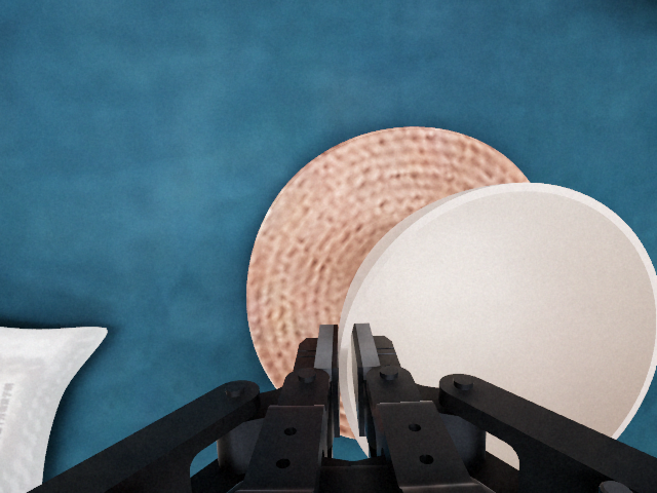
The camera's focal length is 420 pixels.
Is the distance from the camera to point 619,157 smaller than the distance from the camera to point 575,475?
Nope.
Give the depth of point 350,168 relative to the camera. Round it.
About 19 centimetres.
For the log: distance between point 575,475 and point 285,310? Round it.
About 14 centimetres, straight-line.
camera to point 285,310 distance pls
Round it.
20 centimetres, roughly.
the depth at point 36,422? Round it.
About 18 centimetres.
What depth does the camera see point 378,323 at? Round it.
About 19 centimetres from the camera.
Less than 8 centimetres between the lens and point 534,313?
Nope.
